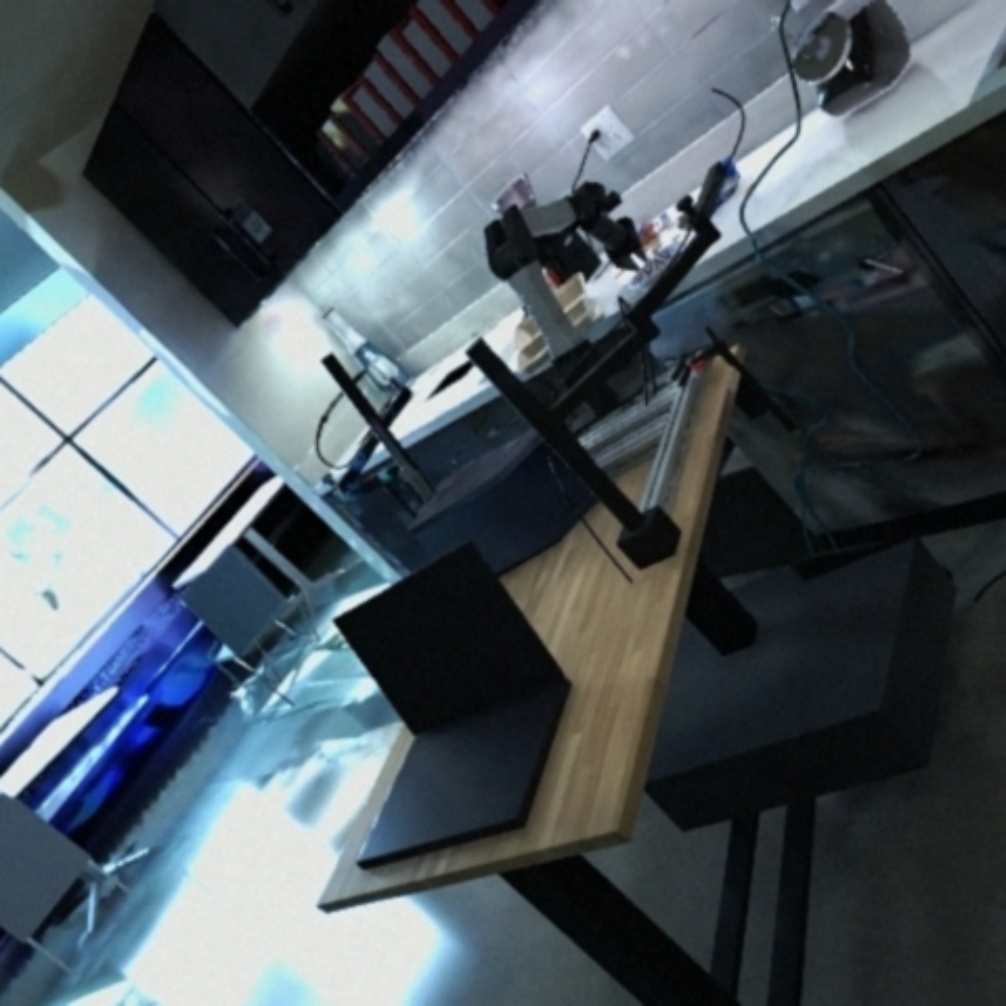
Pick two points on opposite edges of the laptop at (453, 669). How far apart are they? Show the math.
Actual span ≈ 39.5 cm
Edge pixels: (443, 555), (470, 842)
Span in the image = √((470 − 443)² + (842 − 555)²) = 288 px
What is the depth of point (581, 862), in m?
1.37
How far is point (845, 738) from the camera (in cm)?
164.1
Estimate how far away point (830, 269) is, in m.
1.83
